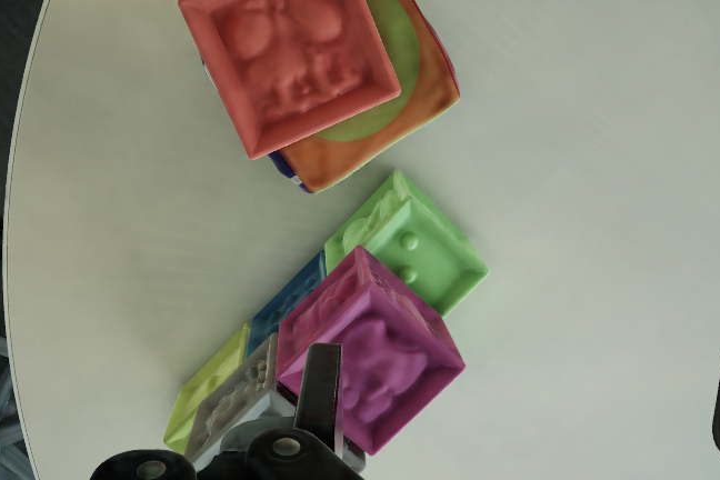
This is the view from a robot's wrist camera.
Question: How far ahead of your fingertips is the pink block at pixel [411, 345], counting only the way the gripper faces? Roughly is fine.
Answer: About 13 centimeters, forward only.

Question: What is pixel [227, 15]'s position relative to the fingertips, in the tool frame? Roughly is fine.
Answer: 8 centimeters to the left, 7 centimeters up and 10 centimeters forward in the gripper frame.

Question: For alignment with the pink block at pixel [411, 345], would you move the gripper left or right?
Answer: Hmm, left.

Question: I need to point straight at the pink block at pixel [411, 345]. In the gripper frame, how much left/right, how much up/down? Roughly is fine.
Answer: The sideways and vertical offset from the gripper's axis to the pink block at pixel [411, 345] is 2 centimeters to the left and 5 centimeters down.

